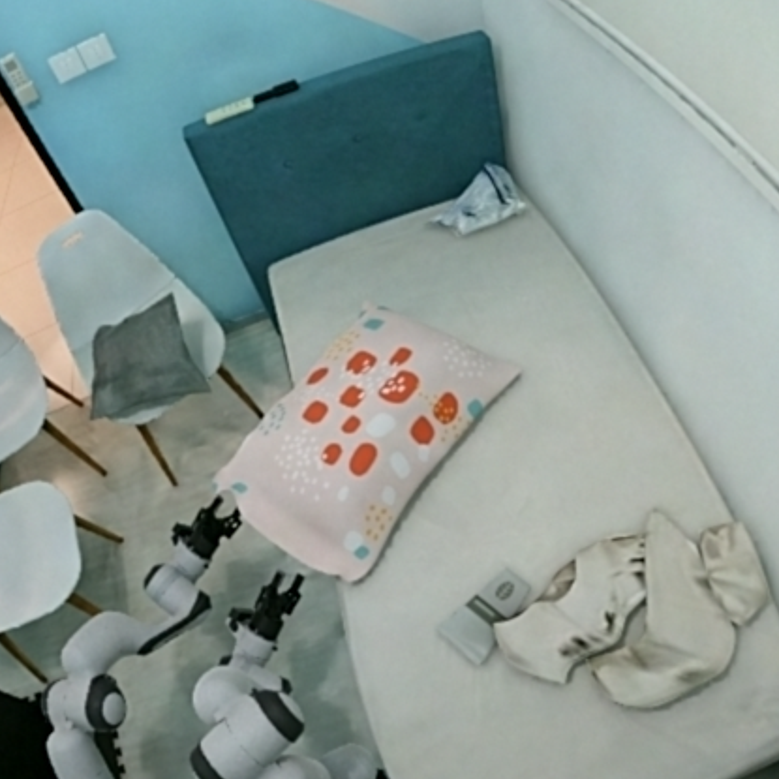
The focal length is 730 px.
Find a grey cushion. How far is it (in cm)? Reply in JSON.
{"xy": [156, 355], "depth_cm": 196.3}
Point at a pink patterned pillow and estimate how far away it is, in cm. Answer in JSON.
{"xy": [410, 389], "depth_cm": 167.9}
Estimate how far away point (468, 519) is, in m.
1.64
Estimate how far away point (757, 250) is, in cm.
108.0
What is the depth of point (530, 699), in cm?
142.0
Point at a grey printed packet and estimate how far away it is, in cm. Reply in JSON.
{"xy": [475, 635], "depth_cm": 149.5}
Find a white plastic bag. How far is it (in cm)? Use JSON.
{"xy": [468, 216], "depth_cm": 215.2}
